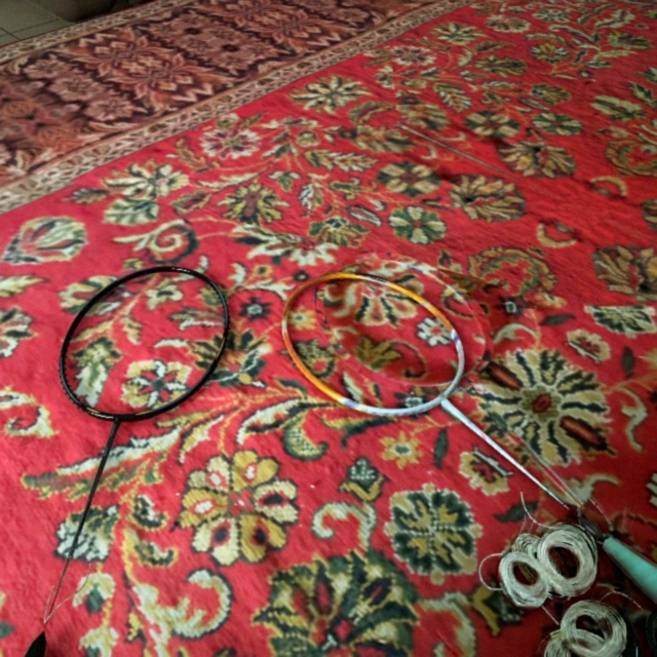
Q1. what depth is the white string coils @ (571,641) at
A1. 46.3 centimeters or so.

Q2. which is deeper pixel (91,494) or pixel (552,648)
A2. Farther: pixel (91,494)

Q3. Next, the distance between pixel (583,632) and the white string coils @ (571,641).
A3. That's roughly 2.7 centimeters.

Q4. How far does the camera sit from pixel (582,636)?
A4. Its depth is about 47.7 centimeters.

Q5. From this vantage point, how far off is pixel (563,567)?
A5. I'd say 51.8 centimeters.

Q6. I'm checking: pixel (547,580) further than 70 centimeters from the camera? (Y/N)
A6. N

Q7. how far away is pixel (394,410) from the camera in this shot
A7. I'd estimate 62.4 centimeters.

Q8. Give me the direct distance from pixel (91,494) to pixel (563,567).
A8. Best guess: 44.9 centimeters.

